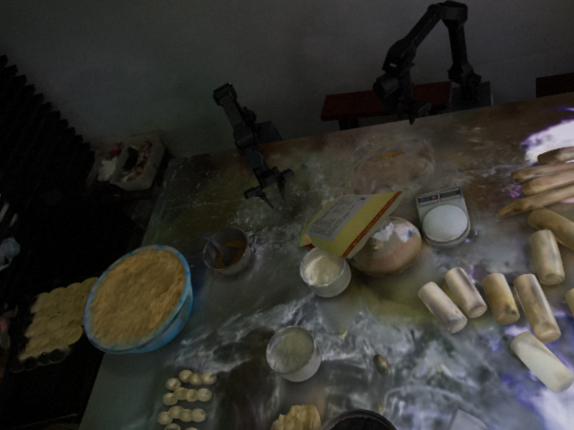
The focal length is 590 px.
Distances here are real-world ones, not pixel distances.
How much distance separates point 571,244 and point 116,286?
1.521 m

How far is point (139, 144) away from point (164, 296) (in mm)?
1603

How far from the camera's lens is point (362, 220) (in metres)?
1.846

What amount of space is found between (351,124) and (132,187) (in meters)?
1.247

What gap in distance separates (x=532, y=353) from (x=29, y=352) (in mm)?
1830

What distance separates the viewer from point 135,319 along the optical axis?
2040 millimetres

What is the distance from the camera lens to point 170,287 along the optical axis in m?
2.061

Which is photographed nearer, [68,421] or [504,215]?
[504,215]

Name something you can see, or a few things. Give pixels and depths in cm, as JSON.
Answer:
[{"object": "long pale rod", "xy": [562, 156], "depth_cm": 188.3}, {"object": "digital kitchen scale", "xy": [438, 226], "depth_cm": 190.4}, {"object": "dough roll", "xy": [548, 367], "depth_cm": 149.9}]

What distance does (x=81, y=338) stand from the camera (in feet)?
7.454

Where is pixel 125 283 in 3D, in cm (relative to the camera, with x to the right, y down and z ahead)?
(-59.0, 24.8, 216.3)

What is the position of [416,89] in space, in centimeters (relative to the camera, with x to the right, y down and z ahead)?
(56.5, -54.5, 261.1)

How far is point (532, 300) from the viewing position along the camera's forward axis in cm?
162.1

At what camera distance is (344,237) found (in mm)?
1835

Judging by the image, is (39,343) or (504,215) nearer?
(504,215)

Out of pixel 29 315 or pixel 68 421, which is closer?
pixel 68 421

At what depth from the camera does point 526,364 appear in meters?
1.547

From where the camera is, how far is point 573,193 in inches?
70.85
